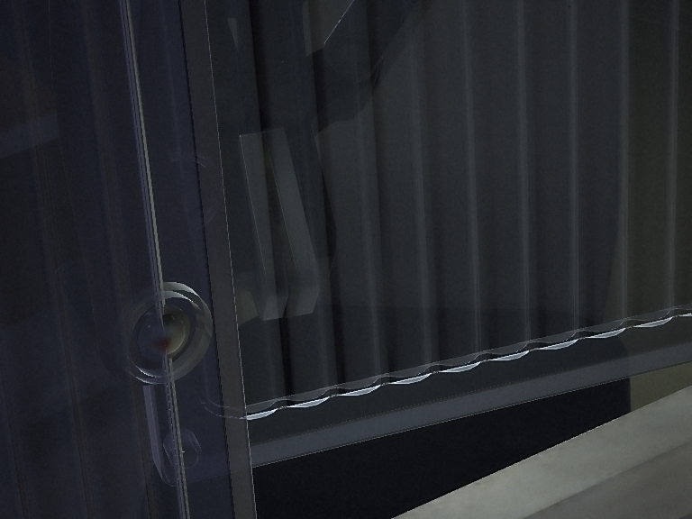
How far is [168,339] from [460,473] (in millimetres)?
1601

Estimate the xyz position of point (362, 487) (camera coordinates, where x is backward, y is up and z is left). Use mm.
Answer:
(-1904, -229, -17)

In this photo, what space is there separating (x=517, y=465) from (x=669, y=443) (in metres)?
0.03

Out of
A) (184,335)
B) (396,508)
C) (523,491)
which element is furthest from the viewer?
(396,508)

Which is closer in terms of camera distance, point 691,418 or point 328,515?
point 691,418

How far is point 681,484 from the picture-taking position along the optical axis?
0.40 metres

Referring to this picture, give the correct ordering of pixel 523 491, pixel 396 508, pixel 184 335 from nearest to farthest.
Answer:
pixel 184 335, pixel 523 491, pixel 396 508

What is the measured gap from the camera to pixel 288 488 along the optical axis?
1.91 meters

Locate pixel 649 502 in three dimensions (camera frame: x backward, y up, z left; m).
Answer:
(-0.393, -0.050, -0.063)

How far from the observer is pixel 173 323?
321 mm

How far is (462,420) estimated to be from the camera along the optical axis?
1980 millimetres

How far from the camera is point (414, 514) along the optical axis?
0.38 m

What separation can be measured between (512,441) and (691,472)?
154.5cm

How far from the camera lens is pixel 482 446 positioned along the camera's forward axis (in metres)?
1.93

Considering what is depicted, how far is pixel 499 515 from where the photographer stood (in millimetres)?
374

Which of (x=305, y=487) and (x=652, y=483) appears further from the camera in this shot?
(x=305, y=487)

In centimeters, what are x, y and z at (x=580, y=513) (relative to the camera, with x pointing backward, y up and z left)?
(-38.2, -5.1, -4.7)

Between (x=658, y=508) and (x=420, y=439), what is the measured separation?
1568mm

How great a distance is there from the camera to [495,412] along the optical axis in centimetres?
198.5

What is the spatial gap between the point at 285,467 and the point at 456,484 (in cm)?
17.8

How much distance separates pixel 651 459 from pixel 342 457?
1.56 metres

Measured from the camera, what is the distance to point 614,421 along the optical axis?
15.85 inches

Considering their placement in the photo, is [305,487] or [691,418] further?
[305,487]
